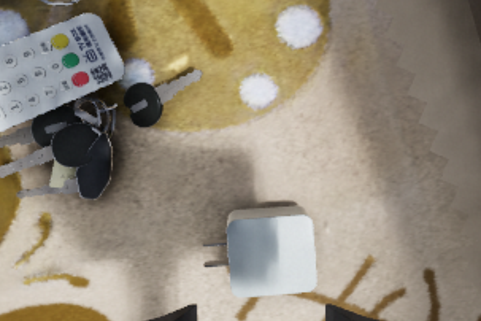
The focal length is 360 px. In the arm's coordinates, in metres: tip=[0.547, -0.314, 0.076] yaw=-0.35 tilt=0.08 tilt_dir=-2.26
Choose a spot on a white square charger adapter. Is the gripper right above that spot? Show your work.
White square charger adapter: pixel (264, 264)
Going straight down, the gripper lands at: (261, 256)
Gap right in the image ~ 0.002 m
Gap up in the image ~ -0.005 m
Image right, in the arm's axes = (cos(yaw), sin(yaw)) = (cos(-0.35), sin(-0.35)) = (0.939, -0.343)
Image up, in the arm's axes = (-sin(yaw), cos(yaw)) = (0.343, 0.939)
Move = gap right * image right + gap up * image up = 0.002 * (0.939, -0.343) + (-0.005) * (0.343, 0.939) = (0.000, -0.005) m
Goal = tip + move = (0.547, -0.314) + (0.000, -0.005) = (0.547, -0.319) m
Length of the move = sqrt(0.000**2 + (-0.005)**2) = 0.005 m
Lined up (within 0.02 m)? 0.005 < 0.02, so yes
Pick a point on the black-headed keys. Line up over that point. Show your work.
Black-headed keys: pixel (78, 135)
Going straight down, the gripper lands at: (261, 256)
Gap right in the image ~ -0.112 m
Gap up in the image ~ 0.069 m
Image right, in the arm's axes = (cos(yaw), sin(yaw)) = (cos(-0.35), sin(-0.35)) = (0.939, -0.343)
Image up, in the arm's axes = (-sin(yaw), cos(yaw)) = (0.343, 0.939)
Move = gap right * image right + gap up * image up = -0.112 * (0.939, -0.343) + 0.069 * (0.343, 0.939) = (-0.082, 0.103) m
Goal = tip + move = (0.547, -0.314) + (-0.082, 0.103) = (0.465, -0.211) m
Length of the move = sqrt((-0.082)**2 + 0.103**2) = 0.132 m
Lined up before the move (within 0.02 m)? 0.132 >= 0.02, so no
